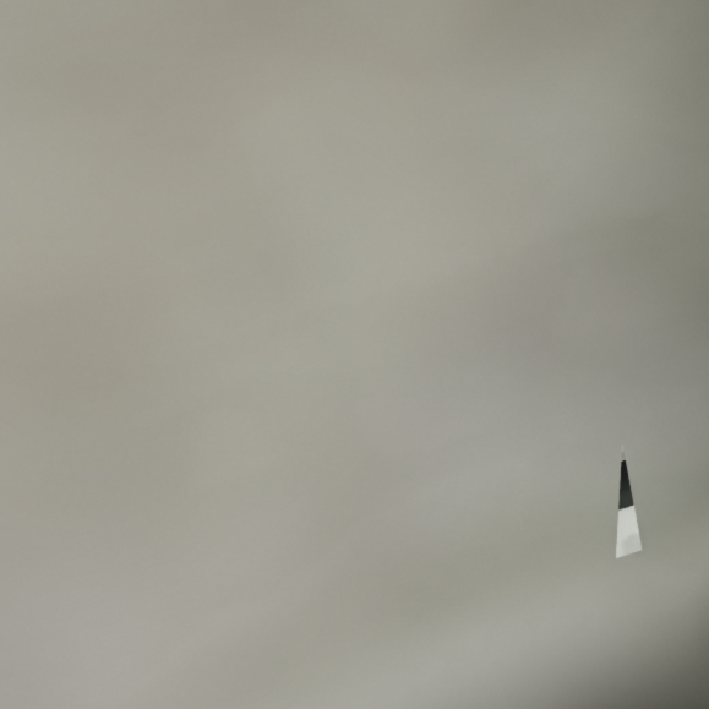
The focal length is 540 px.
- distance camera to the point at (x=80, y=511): 329 mm
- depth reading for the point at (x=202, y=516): 339 mm
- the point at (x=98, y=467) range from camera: 326 mm
